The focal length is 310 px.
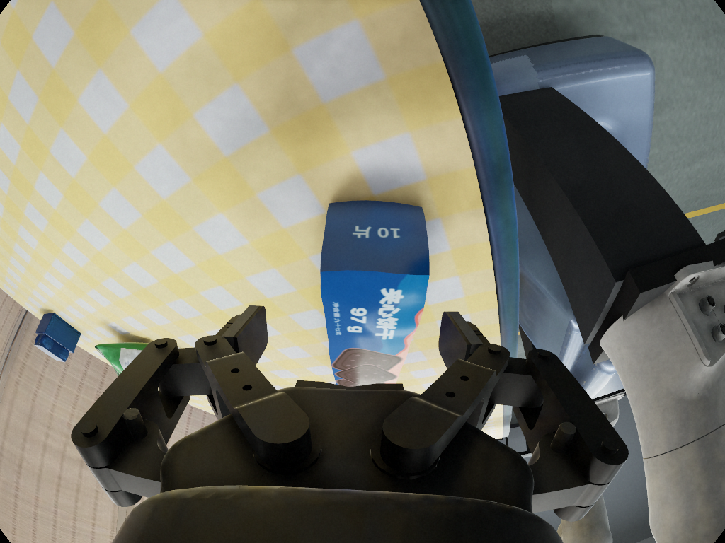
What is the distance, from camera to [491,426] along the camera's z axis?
0.71 m

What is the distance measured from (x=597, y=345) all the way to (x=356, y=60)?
38.0cm

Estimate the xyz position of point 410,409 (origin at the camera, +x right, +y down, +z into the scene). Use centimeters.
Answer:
(1.0, 2.9, 6.0)

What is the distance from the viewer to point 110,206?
155mm

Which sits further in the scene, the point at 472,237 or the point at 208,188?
the point at 472,237

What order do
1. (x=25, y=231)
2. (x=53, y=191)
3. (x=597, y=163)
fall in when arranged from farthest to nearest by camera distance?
(x=597, y=163) → (x=25, y=231) → (x=53, y=191)

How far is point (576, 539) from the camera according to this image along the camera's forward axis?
1.075 feet

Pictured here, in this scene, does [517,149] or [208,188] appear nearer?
[208,188]

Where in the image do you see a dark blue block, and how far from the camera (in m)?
(65,341), 0.314 m

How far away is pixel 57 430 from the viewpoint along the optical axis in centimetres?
47.9

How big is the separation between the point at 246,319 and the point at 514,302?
20.6 cm

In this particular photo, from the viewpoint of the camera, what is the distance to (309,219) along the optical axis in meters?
0.17

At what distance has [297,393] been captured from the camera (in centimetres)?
7.7

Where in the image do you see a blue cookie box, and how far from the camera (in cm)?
[386,264], 13.0 cm

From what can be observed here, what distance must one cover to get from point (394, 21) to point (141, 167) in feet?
0.49

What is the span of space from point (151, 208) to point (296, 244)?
9.9 cm

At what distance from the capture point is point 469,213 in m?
0.16

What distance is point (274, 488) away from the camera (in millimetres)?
25

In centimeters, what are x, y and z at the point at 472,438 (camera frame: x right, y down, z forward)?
(2.5, 3.9, 6.0)
